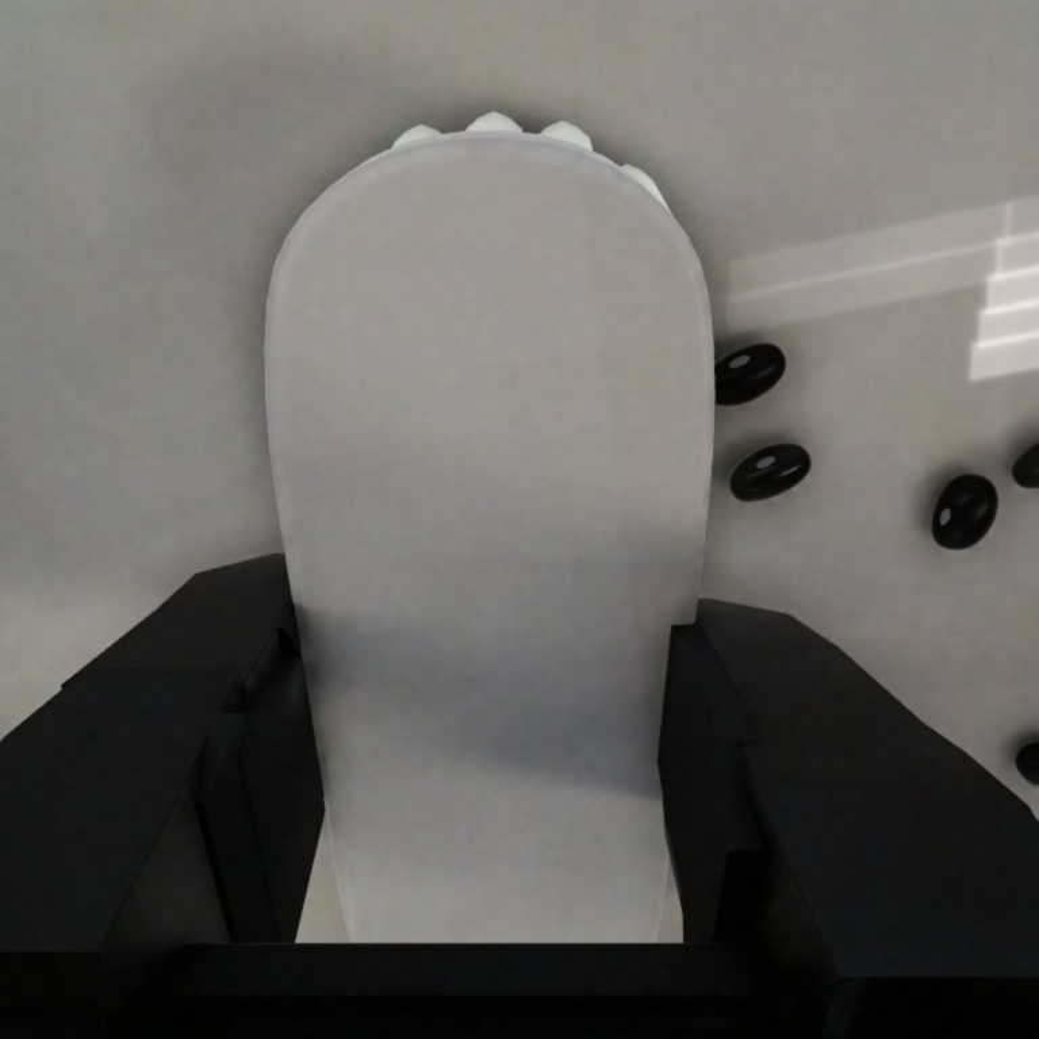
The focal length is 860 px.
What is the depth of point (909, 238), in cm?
8.6
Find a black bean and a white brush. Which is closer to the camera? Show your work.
Black bean: pixel (760, 361), depth: about 8.7 cm
White brush: pixel (494, 402), depth: about 6.5 cm
Compare the depths: 6.5 < 8.7
Closer to the camera: white brush
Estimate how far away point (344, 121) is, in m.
0.080
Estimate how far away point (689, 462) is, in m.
0.068
